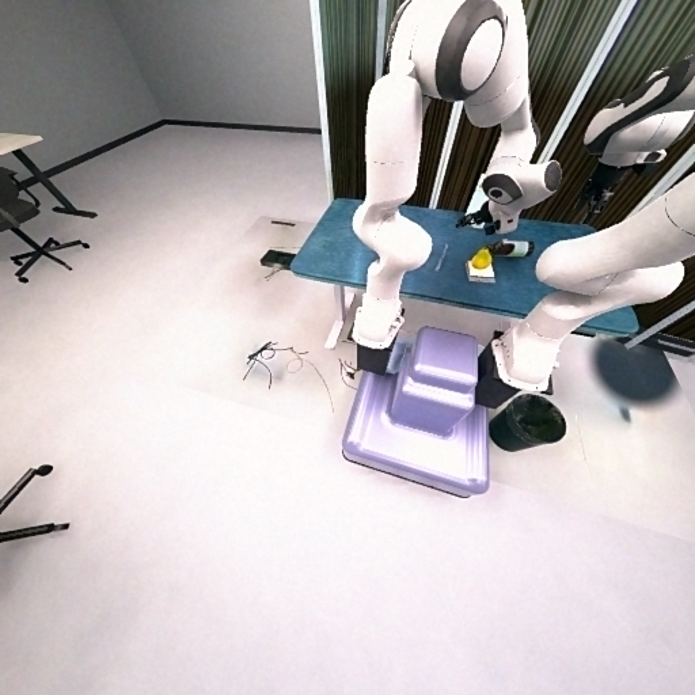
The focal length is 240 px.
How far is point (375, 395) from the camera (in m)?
1.138
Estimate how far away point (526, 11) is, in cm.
99.0
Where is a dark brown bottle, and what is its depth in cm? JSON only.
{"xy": [509, 246], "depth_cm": 107.8}
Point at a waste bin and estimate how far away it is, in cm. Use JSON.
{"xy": [530, 426], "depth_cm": 130.3}
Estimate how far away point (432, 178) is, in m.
1.577
